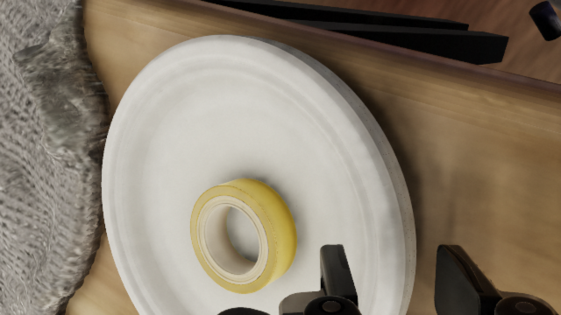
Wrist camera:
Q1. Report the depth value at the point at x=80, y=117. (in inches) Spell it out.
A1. eleven inches

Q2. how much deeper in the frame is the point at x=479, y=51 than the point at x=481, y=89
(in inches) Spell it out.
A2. twenty-six inches

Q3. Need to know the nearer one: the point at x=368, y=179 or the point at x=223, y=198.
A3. the point at x=368, y=179

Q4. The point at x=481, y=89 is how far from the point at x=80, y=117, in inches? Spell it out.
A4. eight inches

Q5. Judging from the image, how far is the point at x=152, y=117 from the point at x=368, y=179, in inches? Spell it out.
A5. four inches

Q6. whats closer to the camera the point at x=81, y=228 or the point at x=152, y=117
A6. the point at x=152, y=117

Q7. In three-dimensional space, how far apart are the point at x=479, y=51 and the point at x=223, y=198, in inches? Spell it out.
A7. twenty-nine inches

